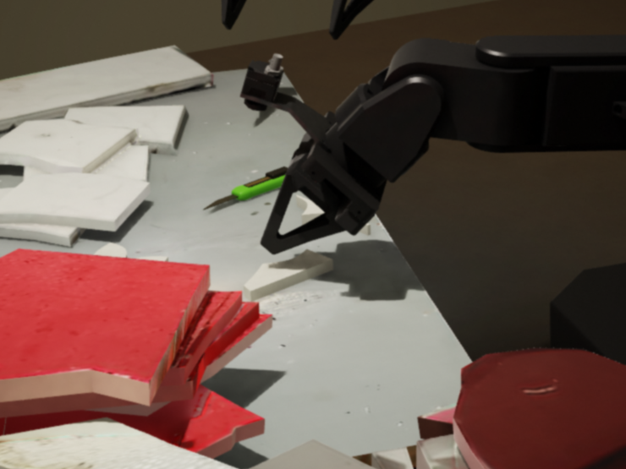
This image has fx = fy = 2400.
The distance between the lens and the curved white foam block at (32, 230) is 6ft.
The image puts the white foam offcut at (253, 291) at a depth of 6ft.
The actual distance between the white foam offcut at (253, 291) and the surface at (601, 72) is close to 1ft.
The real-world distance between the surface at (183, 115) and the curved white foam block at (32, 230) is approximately 1ft.
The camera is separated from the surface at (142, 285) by 5ft.
